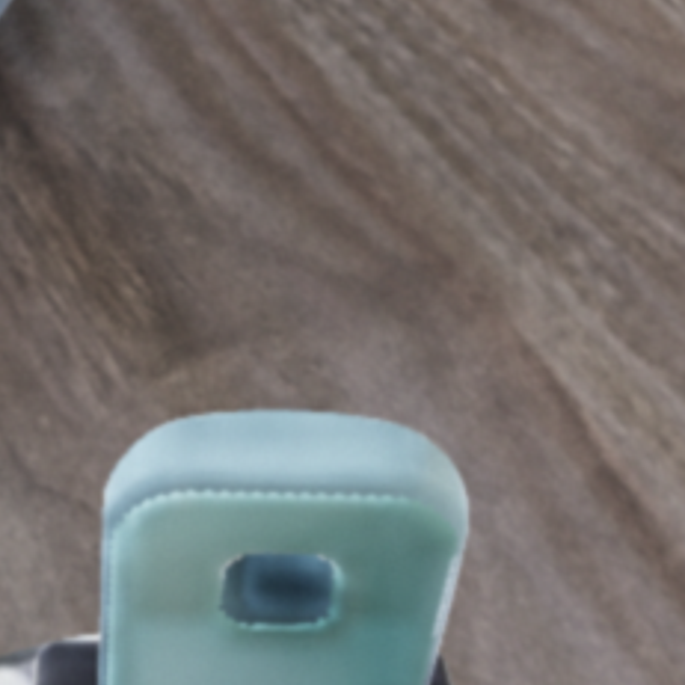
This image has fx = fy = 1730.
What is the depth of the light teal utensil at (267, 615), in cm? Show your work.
True size ≈ 2.1 cm
Edge pixels: (101, 612), (444, 620)
Size in pixels = √((444 − 101)² + (620 − 612)²) = 343 px
Distance from the camera = focal length × true size / size in pixels = 1730 × 2.1 / 343 = 10.6 cm
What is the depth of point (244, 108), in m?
0.358
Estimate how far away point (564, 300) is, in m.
0.329
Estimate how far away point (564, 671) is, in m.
0.285
